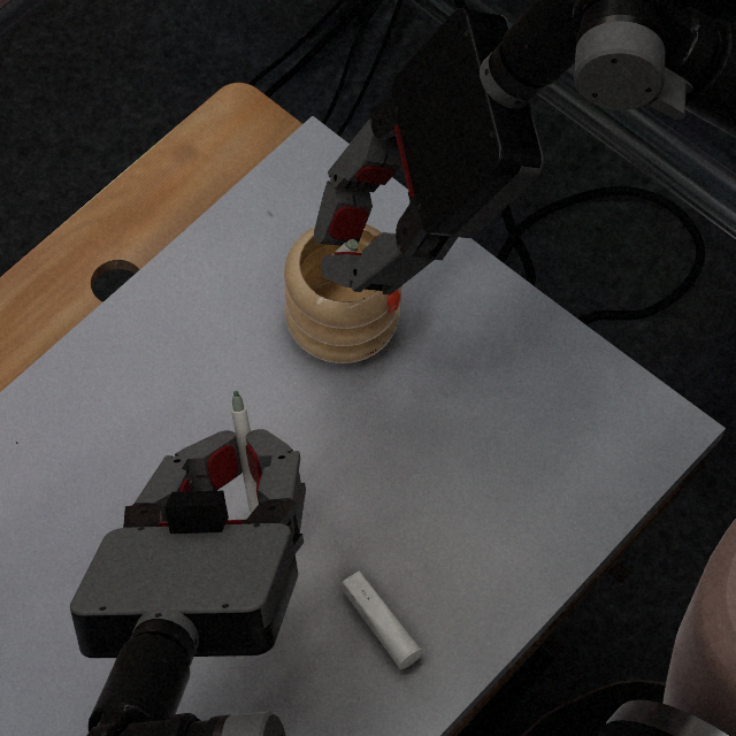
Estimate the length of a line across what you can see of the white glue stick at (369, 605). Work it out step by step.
Physical size ≈ 6.5 cm
Edges: (347, 577), (393, 635)
Apparent size = √((393 - 347)² + (635 - 577)²) = 74 px
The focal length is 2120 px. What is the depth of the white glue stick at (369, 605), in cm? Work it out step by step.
Distance = focal length · physical size / apparent size = 2120 · 6.5 / 74 = 186.2 cm
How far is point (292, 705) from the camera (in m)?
1.748
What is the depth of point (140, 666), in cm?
141.1
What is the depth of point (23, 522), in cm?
181.8
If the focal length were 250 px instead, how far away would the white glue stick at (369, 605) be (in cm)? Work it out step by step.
Distance = focal length · physical size / apparent size = 250 · 6.5 / 74 = 22.0 cm
